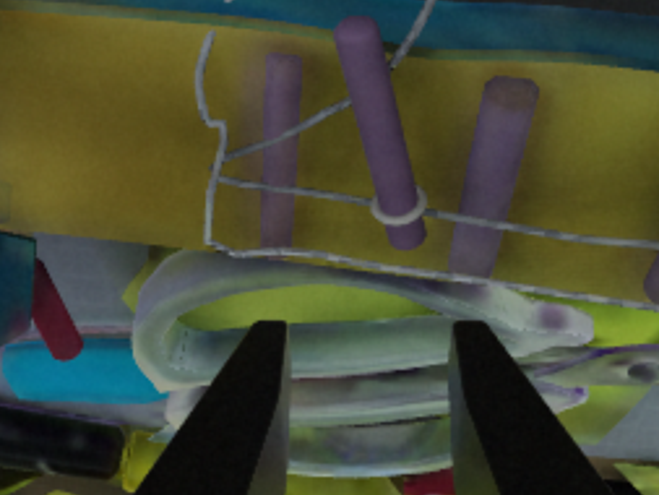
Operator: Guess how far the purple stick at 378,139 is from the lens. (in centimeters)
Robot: 14.7 centimeters
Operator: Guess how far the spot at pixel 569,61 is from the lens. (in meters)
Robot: 0.146 meters
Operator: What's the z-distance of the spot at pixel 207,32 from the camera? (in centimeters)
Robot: 14.8 centimeters
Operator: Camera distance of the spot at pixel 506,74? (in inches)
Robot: 5.9 inches
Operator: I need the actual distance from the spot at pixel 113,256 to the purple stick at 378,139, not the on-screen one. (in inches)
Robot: 3.8 inches
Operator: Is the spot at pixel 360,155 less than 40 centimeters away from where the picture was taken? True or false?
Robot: true
